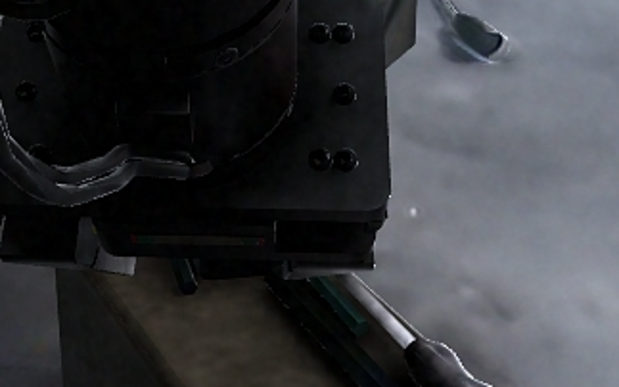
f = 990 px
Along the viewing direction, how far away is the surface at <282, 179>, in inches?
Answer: 9.3 in
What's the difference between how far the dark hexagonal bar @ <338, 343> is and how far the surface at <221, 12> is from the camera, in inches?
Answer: 8.4 in
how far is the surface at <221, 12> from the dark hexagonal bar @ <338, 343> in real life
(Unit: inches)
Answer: 9.2 in
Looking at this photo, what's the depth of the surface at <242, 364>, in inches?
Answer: 15.5 in
